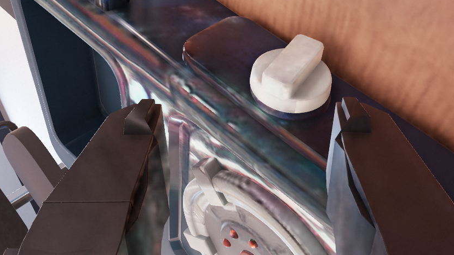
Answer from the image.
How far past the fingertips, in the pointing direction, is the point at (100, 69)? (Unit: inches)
6.1 inches

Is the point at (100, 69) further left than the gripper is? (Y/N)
Y

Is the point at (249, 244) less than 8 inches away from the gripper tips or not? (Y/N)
Y

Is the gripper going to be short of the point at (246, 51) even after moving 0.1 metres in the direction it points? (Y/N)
N

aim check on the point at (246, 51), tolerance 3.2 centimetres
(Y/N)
Y

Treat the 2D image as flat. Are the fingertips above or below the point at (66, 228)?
above

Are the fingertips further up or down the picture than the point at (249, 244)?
up

